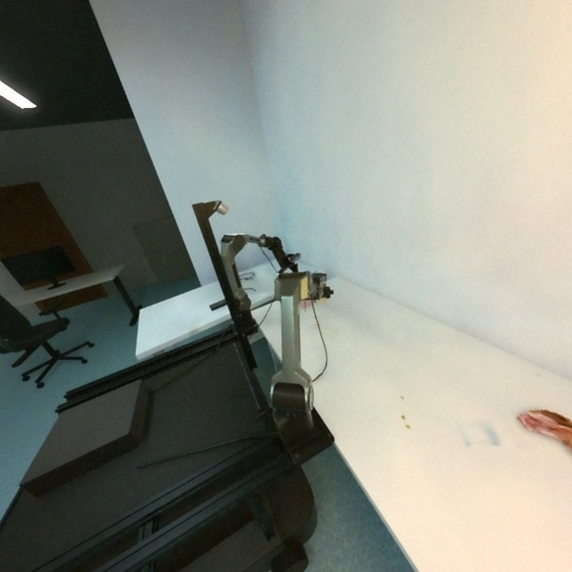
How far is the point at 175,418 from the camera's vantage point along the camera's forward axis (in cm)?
70.2

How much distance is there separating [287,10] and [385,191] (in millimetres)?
1002

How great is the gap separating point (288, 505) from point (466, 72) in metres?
1.52

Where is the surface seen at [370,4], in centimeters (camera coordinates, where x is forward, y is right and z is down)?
(71.1, 26.0, -89.0)

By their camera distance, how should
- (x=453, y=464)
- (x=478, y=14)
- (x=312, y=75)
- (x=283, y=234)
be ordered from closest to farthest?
(x=453, y=464) → (x=478, y=14) → (x=312, y=75) → (x=283, y=234)

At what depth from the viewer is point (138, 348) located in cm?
107.0

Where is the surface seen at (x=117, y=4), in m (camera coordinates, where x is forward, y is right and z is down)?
(1.112, -0.884, -1.449)

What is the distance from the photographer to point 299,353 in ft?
1.74

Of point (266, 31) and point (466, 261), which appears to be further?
point (266, 31)

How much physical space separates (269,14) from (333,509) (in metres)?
2.46

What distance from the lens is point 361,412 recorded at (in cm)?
59.5

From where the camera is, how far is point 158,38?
4.018ft

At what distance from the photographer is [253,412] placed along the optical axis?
0.67 metres

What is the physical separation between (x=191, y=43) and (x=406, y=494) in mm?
2223

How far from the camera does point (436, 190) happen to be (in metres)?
0.72

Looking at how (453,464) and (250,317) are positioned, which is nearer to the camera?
(453,464)

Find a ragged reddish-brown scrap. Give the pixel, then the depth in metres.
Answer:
(554, 423), 0.482 metres

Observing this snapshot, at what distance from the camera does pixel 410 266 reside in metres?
0.89
